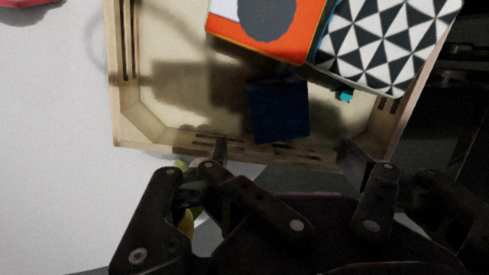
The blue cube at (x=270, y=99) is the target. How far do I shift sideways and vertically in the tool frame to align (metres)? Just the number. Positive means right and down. [-0.003, -0.022]
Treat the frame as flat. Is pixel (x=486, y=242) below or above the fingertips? below
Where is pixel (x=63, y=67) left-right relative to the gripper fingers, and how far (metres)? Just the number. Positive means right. -0.219
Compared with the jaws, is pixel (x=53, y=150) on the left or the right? left
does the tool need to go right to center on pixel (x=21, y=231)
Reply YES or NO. NO
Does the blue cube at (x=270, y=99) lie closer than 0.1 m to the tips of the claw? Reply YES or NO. YES
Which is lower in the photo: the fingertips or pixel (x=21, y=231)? pixel (x=21, y=231)
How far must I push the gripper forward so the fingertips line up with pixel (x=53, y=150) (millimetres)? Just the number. 97
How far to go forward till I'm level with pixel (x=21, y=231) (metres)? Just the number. 0.093
